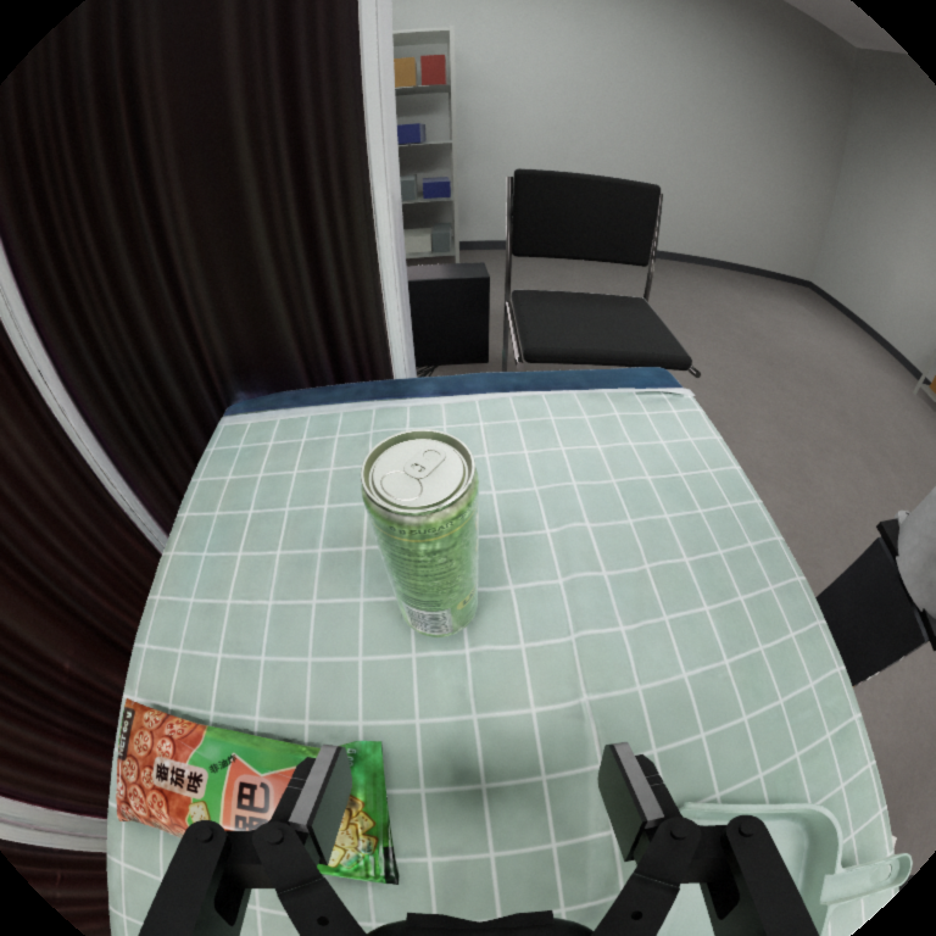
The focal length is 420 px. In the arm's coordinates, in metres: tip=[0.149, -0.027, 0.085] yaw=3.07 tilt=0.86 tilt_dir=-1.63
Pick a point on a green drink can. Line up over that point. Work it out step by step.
Green drink can: at (408, 479)
Spot straight below the gripper: (474, 772)
Offset right in the picture ~ -0.028 m
Offset up in the picture ~ 0.116 m
Picture right, in the arm's axes = (cos(yaw), sin(yaw)) = (cos(3.07), sin(3.07)) = (-0.997, 0.072)
Picture up, in the arm's axes = (-sin(yaw), cos(yaw)) = (-0.072, -0.997)
Move = offset right * picture right + offset up * picture up = -0.028 * (-0.997, 0.072) + 0.116 * (-0.072, -0.997) = (0.020, -0.118) m
New position = tip + move = (0.149, -0.027) + (0.020, -0.118) = (0.169, -0.145) m
Distance to move = sqrt(0.020**2 + (-0.118)**2) = 0.120 m
Lined up already (within 0.02 m)? 0.120 >= 0.02, so no
